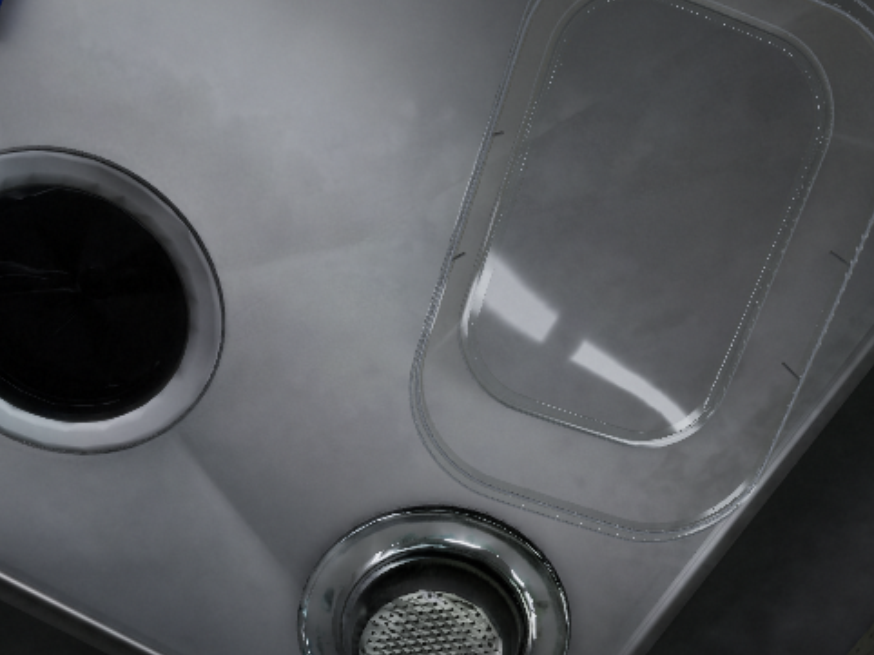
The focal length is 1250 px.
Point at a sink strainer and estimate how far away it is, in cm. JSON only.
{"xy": [446, 639], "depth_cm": 49.8}
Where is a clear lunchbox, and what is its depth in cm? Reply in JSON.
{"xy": [673, 162], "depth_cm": 45.0}
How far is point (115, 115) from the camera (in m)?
0.441
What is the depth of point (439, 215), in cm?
46.1
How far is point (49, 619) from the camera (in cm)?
49.9
